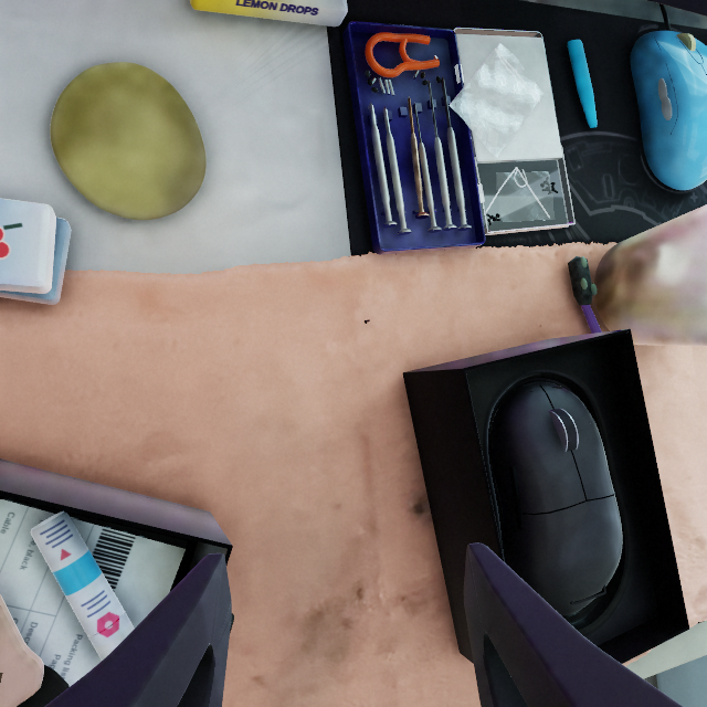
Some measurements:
[request] Kindly provide the distance between the white tube at 59,555 and the black computer mouse at 538,487. Use m.
[reply] 0.22 m
[request] Estimate the distance between the camera and the black computer mouse at 538,487. Use m.
[reply] 0.29 m
[request] Depth comparison between the white tube at 59,555 and the small clear plastic bag at 485,99: which is farther?
[reply] The small clear plastic bag
[request] What's the camera depth reading for the hinged plastic case at 517,204? Use m.
[reply] 0.37 m
[request] So how far away from us is the spot at pixel 31,101 in this picture? Use m.
[reply] 0.28 m
[request] how far away is the spot at pixel 695,306 from the camera in this shot
Use m.
[reply] 0.32 m
